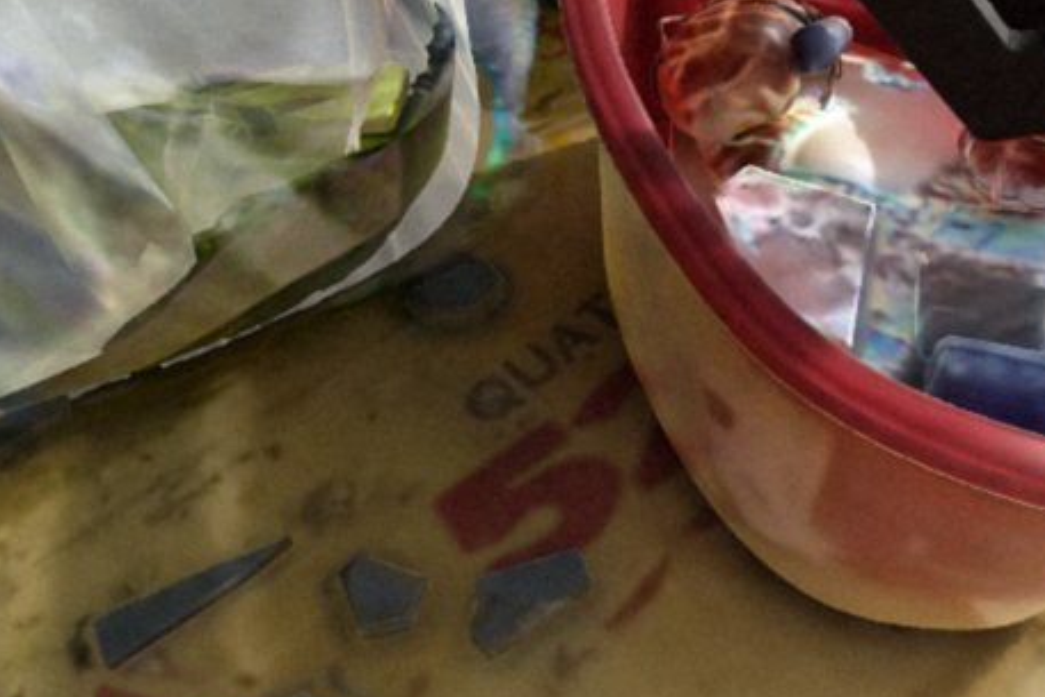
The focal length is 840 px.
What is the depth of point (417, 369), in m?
0.21
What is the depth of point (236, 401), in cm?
20.1
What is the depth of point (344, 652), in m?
0.16
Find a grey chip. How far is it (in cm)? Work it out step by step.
Pixel: (508, 606)
Edge pixels: (469, 630), (581, 555)
Size in the image = sqrt((581 - 469)**2 + (630 - 555)**2) = 135 px
True size ~ 2.7 cm
Distance = focal length * true size / size in the image = 840 * 2.7 / 135 = 16.8 cm
